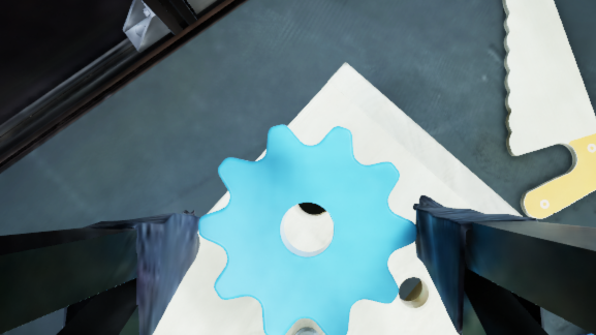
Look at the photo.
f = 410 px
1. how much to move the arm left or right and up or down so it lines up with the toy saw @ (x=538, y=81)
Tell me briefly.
Approximately 164mm to the right and 6mm up.
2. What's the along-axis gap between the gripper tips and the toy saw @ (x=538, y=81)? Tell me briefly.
Roughly 211mm.
